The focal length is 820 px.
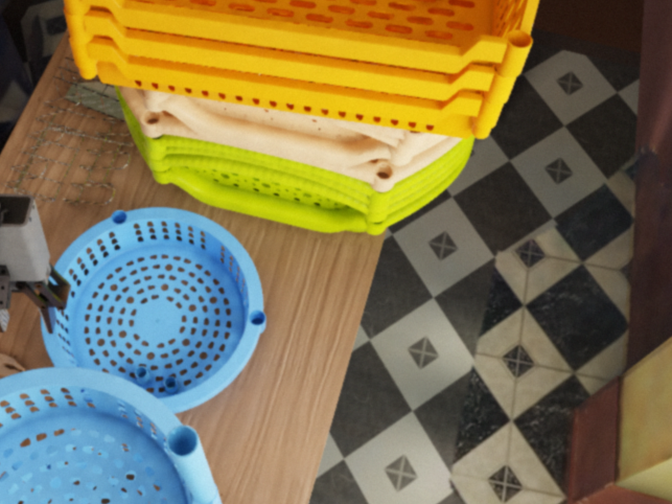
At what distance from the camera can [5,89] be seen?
193.2cm

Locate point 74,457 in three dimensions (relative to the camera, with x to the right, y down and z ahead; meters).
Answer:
(-0.253, 0.199, 0.779)

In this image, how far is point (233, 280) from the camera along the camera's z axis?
115.6 cm

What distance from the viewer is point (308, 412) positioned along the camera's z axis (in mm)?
1088

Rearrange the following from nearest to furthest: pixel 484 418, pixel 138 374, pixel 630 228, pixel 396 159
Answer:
pixel 396 159, pixel 138 374, pixel 484 418, pixel 630 228

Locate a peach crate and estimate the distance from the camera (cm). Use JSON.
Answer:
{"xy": [410, 153], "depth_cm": 95.4}

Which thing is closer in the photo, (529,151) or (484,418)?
(484,418)

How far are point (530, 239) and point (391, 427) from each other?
0.586m

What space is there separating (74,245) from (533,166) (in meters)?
1.359

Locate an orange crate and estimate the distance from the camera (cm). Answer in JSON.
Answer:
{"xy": [484, 116], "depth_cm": 83.6}

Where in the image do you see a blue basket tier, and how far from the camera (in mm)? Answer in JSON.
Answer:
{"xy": [161, 319], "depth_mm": 1125}

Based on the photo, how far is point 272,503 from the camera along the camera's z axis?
103.4cm

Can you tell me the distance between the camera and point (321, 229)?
1153 mm

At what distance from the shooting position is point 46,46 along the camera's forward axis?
2.201 m

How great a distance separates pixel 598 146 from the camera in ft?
7.135

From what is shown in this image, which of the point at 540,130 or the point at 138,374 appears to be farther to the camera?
the point at 540,130

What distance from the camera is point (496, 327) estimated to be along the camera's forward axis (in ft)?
6.359

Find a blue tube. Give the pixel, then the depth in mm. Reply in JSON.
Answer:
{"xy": [177, 442], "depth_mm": 567}

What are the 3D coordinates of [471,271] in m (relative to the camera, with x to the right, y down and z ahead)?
(0.322, 0.046, 1.996)

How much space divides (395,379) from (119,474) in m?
1.145

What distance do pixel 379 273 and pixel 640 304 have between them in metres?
0.580
